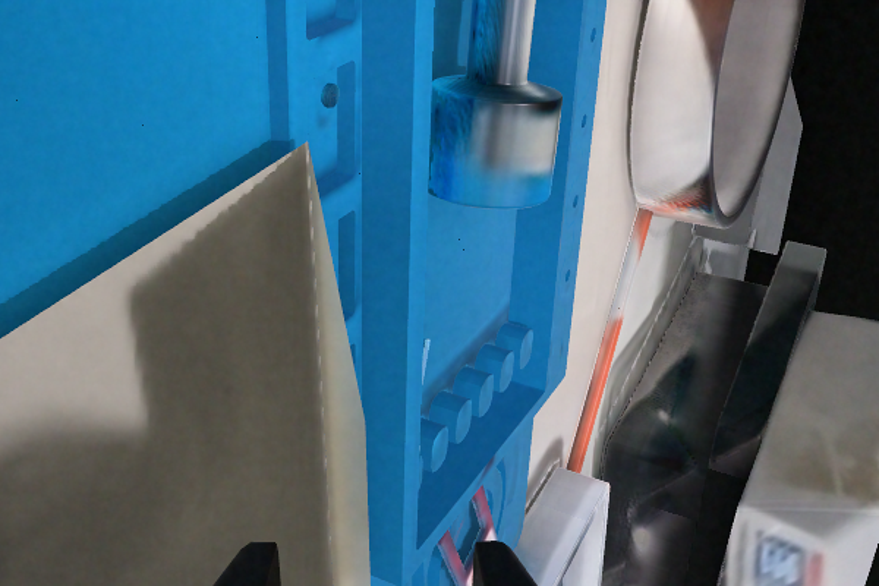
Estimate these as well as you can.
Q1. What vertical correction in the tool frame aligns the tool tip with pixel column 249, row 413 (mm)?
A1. Up: 8 millimeters

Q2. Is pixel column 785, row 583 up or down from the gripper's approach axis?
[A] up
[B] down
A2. [B]

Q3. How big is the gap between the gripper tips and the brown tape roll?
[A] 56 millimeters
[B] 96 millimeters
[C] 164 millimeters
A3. [C]

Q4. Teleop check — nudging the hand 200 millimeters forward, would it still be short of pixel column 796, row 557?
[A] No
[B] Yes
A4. [A]

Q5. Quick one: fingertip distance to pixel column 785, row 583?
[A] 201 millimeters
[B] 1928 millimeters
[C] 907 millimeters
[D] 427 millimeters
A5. [A]

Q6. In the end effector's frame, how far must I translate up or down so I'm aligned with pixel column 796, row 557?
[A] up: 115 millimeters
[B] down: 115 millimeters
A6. [B]

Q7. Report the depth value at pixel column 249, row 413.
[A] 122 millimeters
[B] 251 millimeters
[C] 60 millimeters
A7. [A]

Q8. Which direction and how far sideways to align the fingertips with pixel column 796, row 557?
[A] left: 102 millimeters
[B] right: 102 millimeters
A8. [B]

